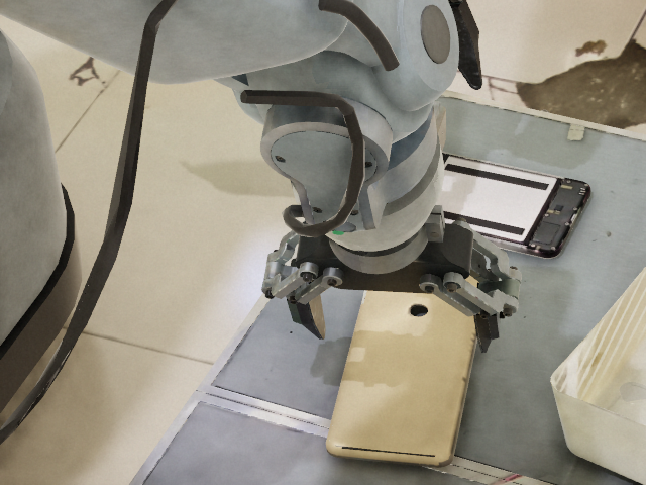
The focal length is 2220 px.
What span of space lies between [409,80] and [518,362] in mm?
341

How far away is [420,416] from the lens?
1233 millimetres

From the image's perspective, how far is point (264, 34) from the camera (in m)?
0.883

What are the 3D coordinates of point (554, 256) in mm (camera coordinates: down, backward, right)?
(8, -1336, 139)

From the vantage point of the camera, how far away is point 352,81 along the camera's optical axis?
964 millimetres

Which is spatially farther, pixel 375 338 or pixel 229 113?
pixel 229 113

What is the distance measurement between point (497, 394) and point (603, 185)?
0.195 metres

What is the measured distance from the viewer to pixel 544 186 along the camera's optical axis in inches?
54.30

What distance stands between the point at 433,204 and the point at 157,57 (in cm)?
23.2

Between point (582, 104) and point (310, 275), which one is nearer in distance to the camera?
point (310, 275)

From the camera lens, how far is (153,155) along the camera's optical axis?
6.129ft

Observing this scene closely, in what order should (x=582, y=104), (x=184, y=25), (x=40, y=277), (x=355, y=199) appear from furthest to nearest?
(x=582, y=104)
(x=40, y=277)
(x=355, y=199)
(x=184, y=25)

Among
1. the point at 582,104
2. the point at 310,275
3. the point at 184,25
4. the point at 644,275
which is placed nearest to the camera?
the point at 184,25

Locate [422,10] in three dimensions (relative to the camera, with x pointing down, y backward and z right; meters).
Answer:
(-0.102, -0.978, 0.044)

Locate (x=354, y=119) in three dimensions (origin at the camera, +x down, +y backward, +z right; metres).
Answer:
(-0.053, -0.957, 0.014)

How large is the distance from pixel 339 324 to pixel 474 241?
156 mm

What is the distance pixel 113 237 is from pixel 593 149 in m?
0.635

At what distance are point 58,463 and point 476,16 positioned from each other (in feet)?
2.034

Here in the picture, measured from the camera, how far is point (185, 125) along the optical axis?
1896 mm

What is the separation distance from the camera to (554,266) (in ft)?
4.374

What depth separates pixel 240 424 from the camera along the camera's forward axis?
1251 mm

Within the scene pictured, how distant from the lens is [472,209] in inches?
53.84

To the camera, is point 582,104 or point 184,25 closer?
point 184,25
